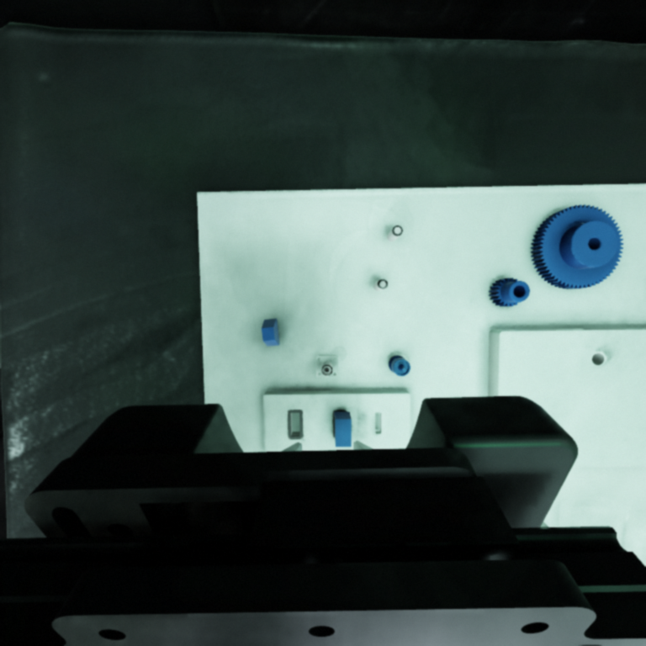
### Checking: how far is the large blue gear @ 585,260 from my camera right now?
0.203 metres.

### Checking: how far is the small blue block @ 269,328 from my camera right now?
0.203 metres.

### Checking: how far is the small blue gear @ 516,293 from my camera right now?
0.215 metres.

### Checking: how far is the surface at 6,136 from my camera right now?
0.227 metres.

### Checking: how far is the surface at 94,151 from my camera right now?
0.229 metres.

